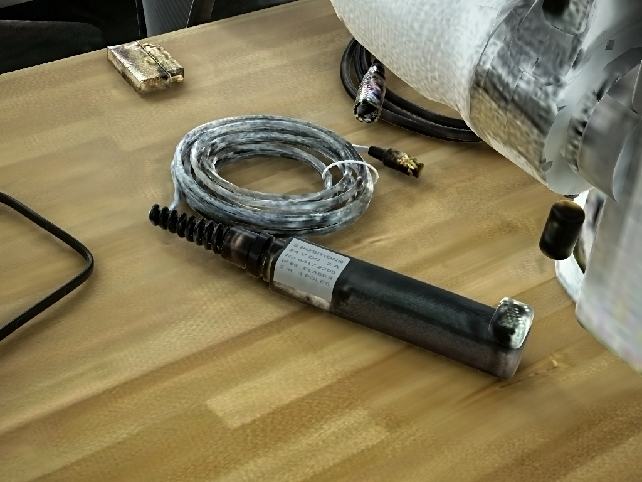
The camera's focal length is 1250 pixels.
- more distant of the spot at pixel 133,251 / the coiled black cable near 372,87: the coiled black cable near 372,87
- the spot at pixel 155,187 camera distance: 92 cm
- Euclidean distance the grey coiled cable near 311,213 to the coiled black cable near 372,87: 17 cm
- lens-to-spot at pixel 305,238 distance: 89 cm
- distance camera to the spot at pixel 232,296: 83 cm
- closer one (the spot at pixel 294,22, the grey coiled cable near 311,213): the grey coiled cable near 311,213
